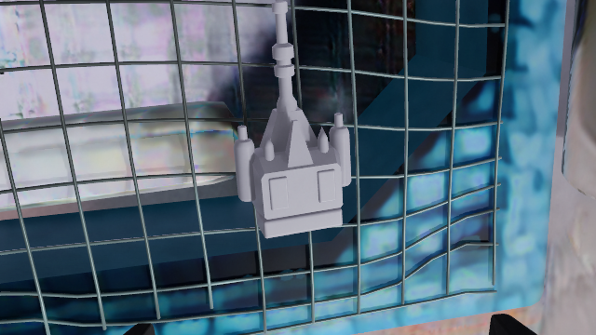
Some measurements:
Looking down the gripper's axis, the fingertips are behind the spot at pixel column 535, row 214 by 10.6 cm.
From where the picture was taken, the spot at pixel column 66, row 248 is about 20.0 cm away.
The side of the gripper that the spot at pixel column 66, row 248 is on is the left.
To be in line with the spot at pixel column 535, row 214, the fingertips should slide 8.0 cm right.
In this image, the spot at pixel column 496, row 231 sits on the gripper's right.
